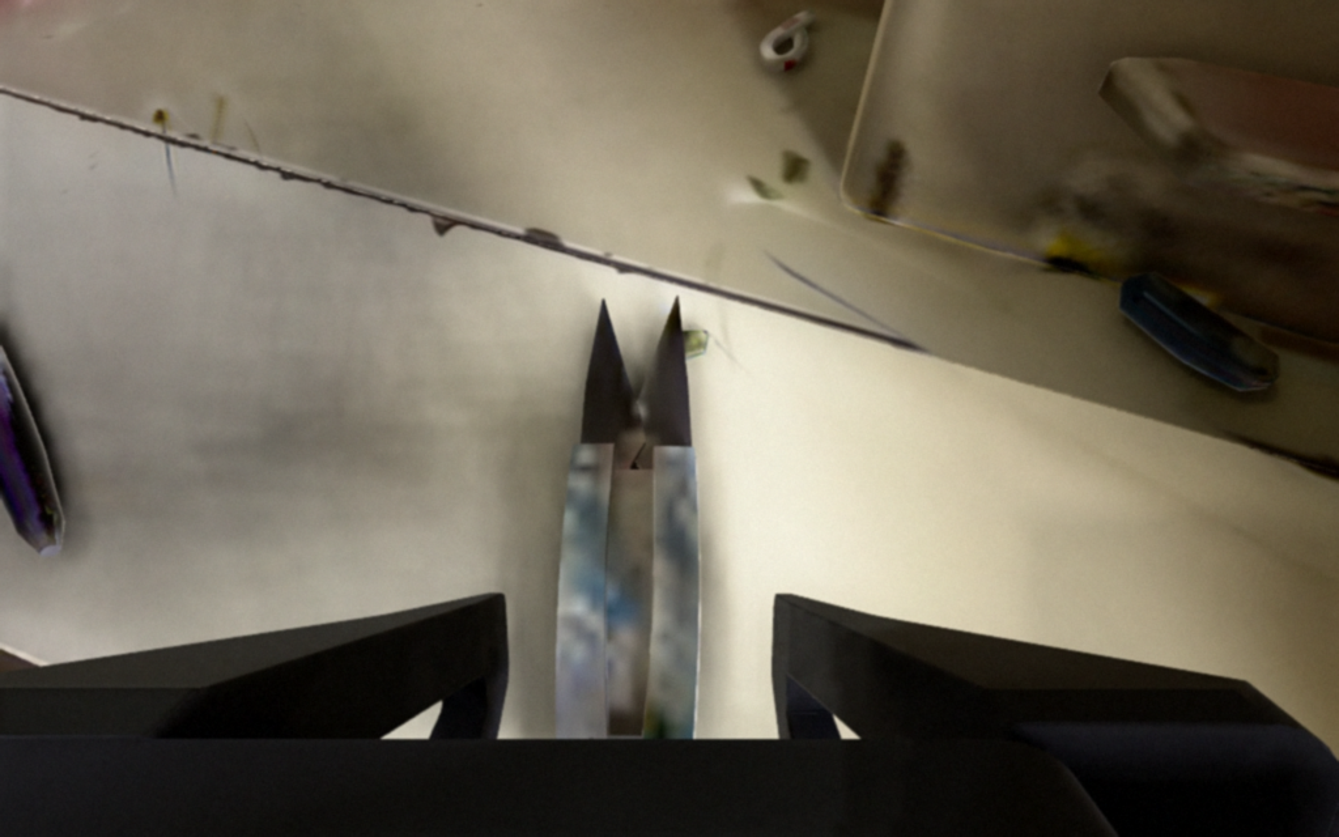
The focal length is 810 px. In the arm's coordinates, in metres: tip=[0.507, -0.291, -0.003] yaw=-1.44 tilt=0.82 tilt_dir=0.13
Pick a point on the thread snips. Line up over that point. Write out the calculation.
Thread snips: pixel (616, 620)
Spot straight below the gripper: (642, 655)
Gap right in the image ≈ -0.004 m
Gap up in the image ≈ 0.006 m
Image right, in the arm's axes = (cos(yaw), sin(yaw)) = (cos(-1.44), sin(-1.44)) = (0.130, -0.991)
Image up, in the arm's axes = (-sin(yaw), cos(yaw)) = (0.991, 0.130)
Move = gap right × image right + gap up × image up = -0.004 × (0.130, -0.991) + 0.006 × (0.991, 0.130) = (0.005, 0.005) m
New position = tip + move = (0.507, -0.291) + (0.005, 0.005) = (0.512, -0.286) m
Distance to move = √(0.005² + 0.005²) = 0.007 m
Lined up to begin with (within 0.02 m)? 0.007 < 0.02, so yes
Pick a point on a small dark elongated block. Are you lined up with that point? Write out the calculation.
Small dark elongated block: pixel (1208, 347)
Spot straight below the gripper: (642, 655)
Gap right in the image ≈ 0.114 m
Gap up in the image ≈ 0.062 m
Image right, in the arm's axes = (cos(yaw), sin(yaw)) = (cos(-1.44), sin(-1.44)) = (0.130, -0.991)
Image up, in the arm's axes = (-sin(yaw), cos(yaw)) = (0.991, 0.130)
Move = gap right × image right + gap up × image up = 0.114 × (0.130, -0.991) + 0.062 × (0.991, 0.130) = (0.076, -0.105) m
New position = tip + move = (0.507, -0.291) + (0.076, -0.105) = (0.583, -0.396) m
Distance to move = √(0.076² + (-0.105)²) = 0.130 m
Lined up (within 0.02 m)? 0.130 ≥ 0.02, so no
